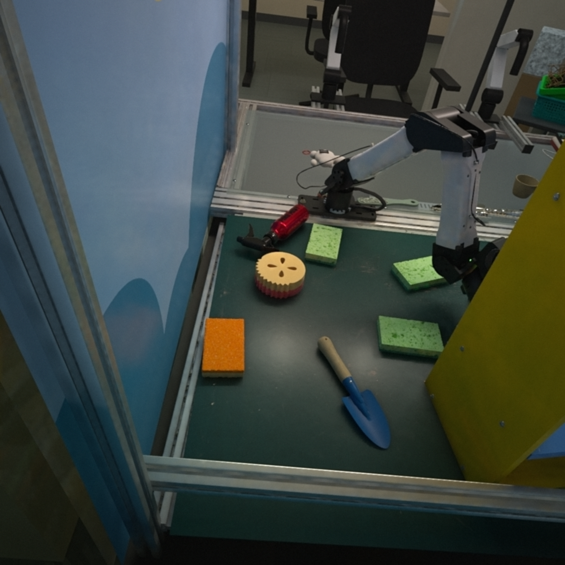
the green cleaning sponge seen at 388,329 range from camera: 817mm
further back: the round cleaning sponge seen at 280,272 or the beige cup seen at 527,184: the beige cup
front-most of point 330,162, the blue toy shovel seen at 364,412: the blue toy shovel seen at 364,412
